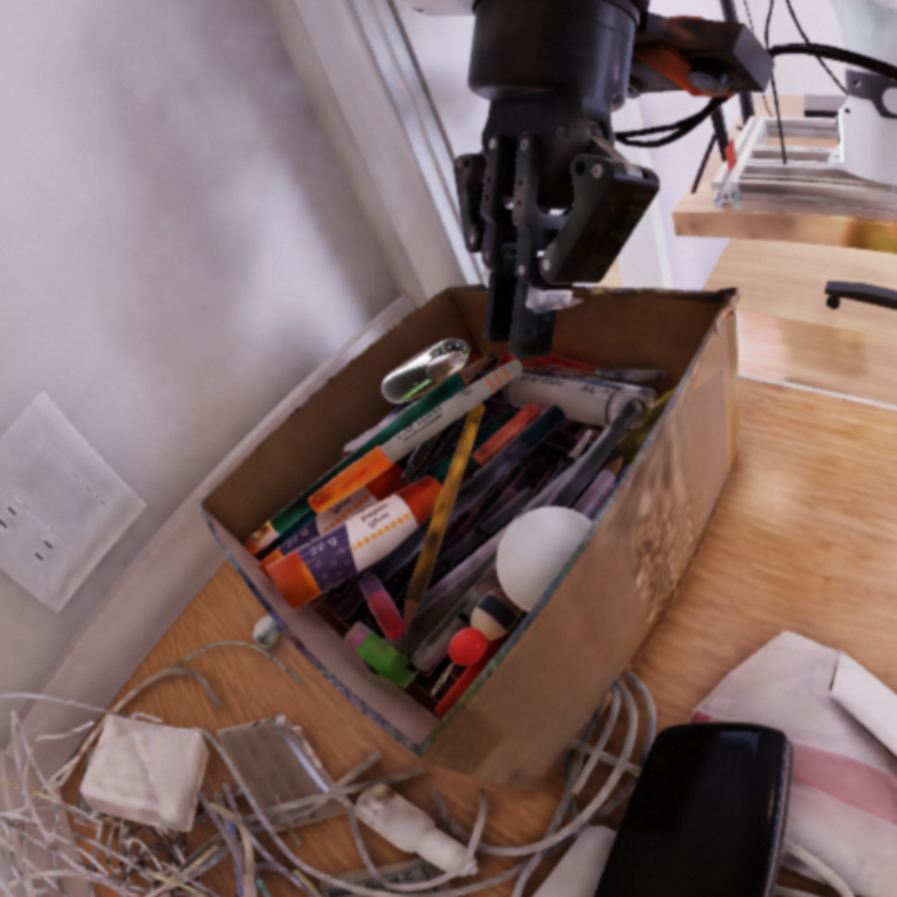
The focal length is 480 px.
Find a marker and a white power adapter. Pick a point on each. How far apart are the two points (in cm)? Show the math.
Marker: at (392, 449), depth ~ 24.6 cm
White power adapter: at (128, 765), depth ~ 17.1 cm
Difference in the image plane ~ 24.7 cm
Depth difference = 24.6 - 17.1 = 7.5 cm
Distance = sqrt(difference in the image plane**2 + depth difference**2) = sqrt(24.7**2 + 7.5**2) = 25.8 cm
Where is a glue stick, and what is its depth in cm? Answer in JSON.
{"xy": [342, 546], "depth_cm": 21.6}
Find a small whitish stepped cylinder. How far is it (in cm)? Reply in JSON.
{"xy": [420, 834], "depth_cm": 15.5}
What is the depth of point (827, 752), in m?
0.14
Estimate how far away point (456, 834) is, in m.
0.17
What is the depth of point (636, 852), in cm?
11.8
